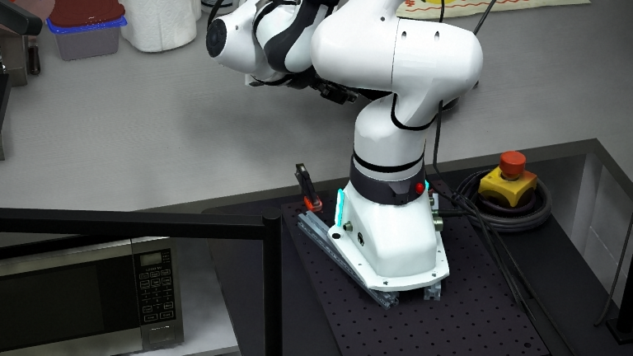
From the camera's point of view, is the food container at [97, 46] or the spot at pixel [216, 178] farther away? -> The food container at [97, 46] sits farther back.
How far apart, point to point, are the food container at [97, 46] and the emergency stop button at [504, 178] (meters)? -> ~0.98 m
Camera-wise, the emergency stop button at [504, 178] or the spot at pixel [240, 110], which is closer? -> the emergency stop button at [504, 178]
